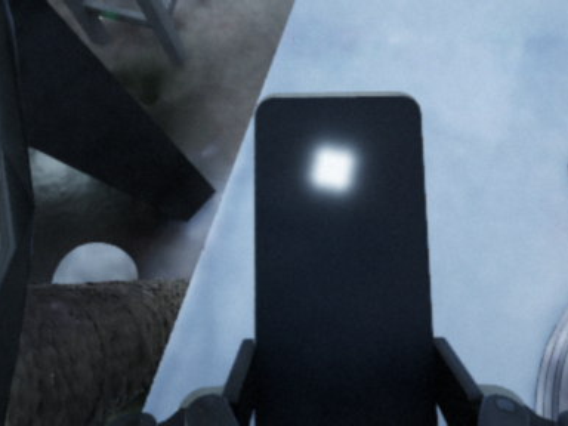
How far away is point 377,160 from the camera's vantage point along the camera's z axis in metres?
0.134

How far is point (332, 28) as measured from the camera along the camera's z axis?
248mm

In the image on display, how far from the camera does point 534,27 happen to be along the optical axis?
0.758 feet

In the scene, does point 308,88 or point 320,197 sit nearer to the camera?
point 320,197

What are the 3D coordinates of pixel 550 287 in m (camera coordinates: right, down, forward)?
(0.184, 0.051, 0.201)

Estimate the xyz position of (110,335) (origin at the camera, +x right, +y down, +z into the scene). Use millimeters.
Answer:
(-222, 158, 442)

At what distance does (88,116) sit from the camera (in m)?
0.450

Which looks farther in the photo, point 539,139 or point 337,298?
point 539,139

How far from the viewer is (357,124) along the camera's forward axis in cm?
13.6

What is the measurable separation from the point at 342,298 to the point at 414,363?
0.127 feet

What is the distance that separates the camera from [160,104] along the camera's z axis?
1.087m

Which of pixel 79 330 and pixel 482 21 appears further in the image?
pixel 79 330

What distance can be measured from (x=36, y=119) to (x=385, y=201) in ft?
1.410

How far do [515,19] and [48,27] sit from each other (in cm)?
42.4

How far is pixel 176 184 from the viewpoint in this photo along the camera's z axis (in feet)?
2.556

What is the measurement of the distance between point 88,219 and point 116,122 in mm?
640

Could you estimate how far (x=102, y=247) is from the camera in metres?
0.990
